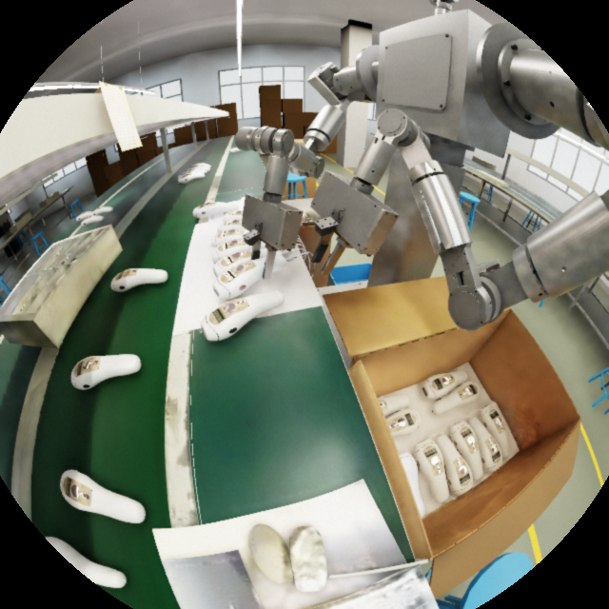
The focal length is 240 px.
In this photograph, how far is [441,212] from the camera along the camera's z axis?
0.976 feet

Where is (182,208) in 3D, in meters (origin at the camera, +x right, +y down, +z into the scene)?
(-0.598, -0.468, 1.010)

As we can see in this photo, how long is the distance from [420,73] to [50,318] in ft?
3.30

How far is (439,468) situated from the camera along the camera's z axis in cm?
44.0

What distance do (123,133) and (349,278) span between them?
5.280 feet

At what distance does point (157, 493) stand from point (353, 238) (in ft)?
1.77

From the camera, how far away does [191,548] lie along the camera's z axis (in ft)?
0.64

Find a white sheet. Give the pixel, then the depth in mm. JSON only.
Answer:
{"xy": [361, 522], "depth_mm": 241}

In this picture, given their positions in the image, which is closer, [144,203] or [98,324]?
[98,324]

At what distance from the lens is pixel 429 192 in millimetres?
301

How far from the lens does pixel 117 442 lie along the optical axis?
0.30m

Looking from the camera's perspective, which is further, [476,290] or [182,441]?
[182,441]

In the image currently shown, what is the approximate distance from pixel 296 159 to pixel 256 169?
1.14 meters

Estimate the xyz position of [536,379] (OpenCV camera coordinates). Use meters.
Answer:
(0.646, 0.208, 0.425)

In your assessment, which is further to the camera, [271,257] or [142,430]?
[271,257]

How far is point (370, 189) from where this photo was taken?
0.36m

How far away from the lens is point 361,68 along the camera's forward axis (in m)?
0.43

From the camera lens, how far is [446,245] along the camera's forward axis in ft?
1.00

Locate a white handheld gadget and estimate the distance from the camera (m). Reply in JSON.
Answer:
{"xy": [466, 390], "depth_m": 0.586}
